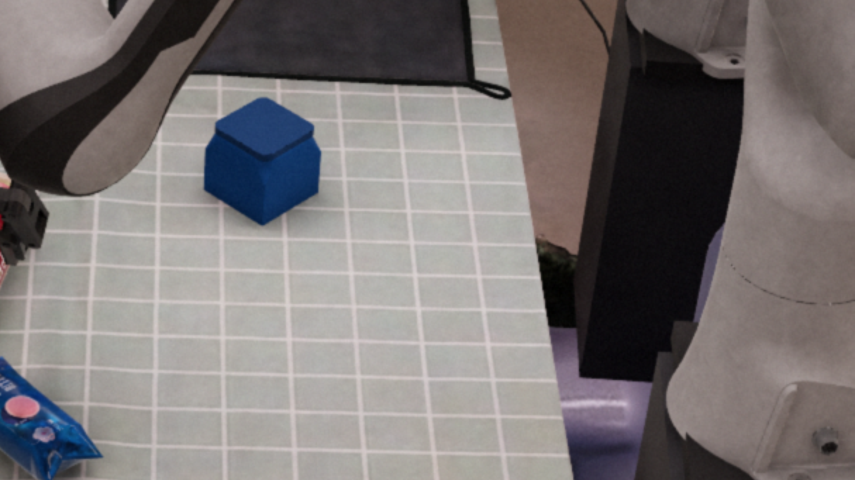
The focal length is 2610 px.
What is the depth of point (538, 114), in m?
3.367
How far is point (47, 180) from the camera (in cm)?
148.5
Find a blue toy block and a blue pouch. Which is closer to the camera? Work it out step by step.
Blue toy block: pixel (282, 147), depth ≈ 190.8 cm
Blue pouch: pixel (16, 407), depth ≈ 171.5 cm
Comparison: 171.5 < 190.8
Closer: blue pouch
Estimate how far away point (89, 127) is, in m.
1.461
